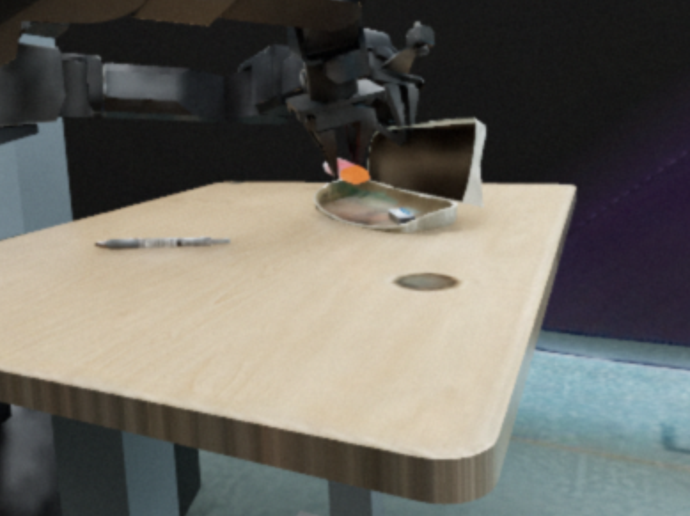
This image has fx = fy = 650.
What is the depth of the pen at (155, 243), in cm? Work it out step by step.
Physical span ≈ 14.2 cm
Endpoints: (94, 243), (227, 243)
Span in pixels = 227 - 94 = 133 px
Depth = focal length * physical span / span in pixels = 650 * 14.2 / 133 = 69.4 cm
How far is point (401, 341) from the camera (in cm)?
39.4
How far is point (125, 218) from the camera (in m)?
0.89
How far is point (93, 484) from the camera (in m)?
0.50
